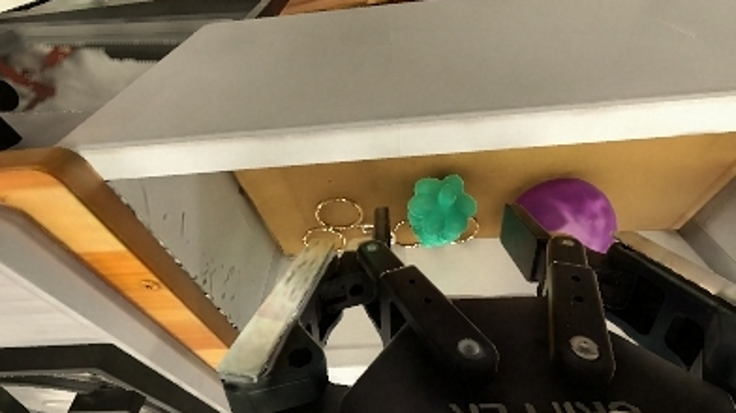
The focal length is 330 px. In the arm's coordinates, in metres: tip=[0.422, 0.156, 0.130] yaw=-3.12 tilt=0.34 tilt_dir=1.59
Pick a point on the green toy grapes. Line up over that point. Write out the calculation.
Green toy grapes: pixel (438, 199)
Where the gripper would land: (432, 161)
Gap right in the picture ≈ 0.001 m
Gap up in the picture ≈ -0.008 m
Picture right, in the arm's axes = (cos(yaw), sin(yaw)) = (cos(-3.12), sin(-3.12)) = (-1.000, -0.022)
Picture up, in the arm's axes = (-sin(yaw), cos(yaw)) = (0.022, -1.000)
Move = gap right · picture right + gap up · picture up = 0.001 · (-1.000, -0.022) + (-0.008) · (0.022, -1.000) = (-0.001, 0.008) m
Target = tip + move = (0.422, 0.156) + (-0.001, 0.008) = (0.421, 0.164) m
Distance to move = √((-0.001)² + 0.008²) = 0.008 m
Lined up to begin with (within 0.02 m)? 0.008 < 0.02, so yes
